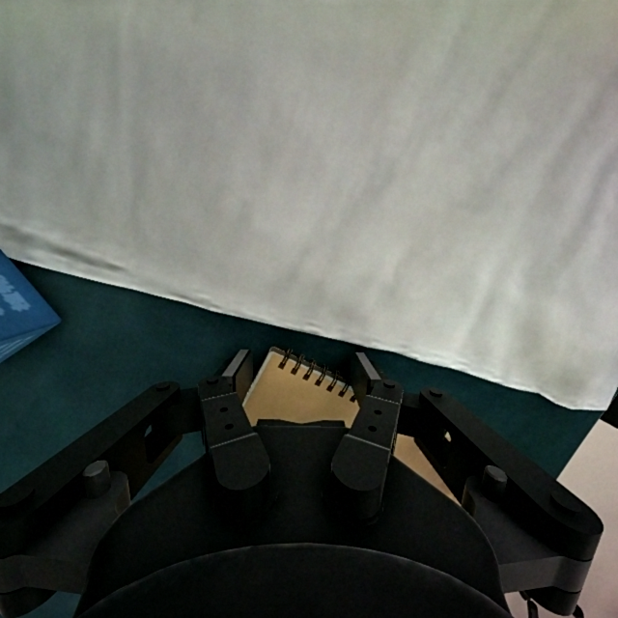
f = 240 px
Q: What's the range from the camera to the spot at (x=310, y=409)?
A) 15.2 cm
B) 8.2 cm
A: A)
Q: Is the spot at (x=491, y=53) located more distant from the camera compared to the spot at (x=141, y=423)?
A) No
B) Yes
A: B)
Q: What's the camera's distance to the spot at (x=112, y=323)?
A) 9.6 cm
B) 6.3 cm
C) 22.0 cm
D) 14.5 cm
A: D)
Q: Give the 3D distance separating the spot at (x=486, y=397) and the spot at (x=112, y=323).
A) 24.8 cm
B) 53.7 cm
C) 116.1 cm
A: A)
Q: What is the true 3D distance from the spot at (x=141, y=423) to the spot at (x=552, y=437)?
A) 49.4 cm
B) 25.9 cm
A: B)
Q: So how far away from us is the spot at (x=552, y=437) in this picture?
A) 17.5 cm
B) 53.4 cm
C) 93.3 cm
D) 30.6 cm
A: A)
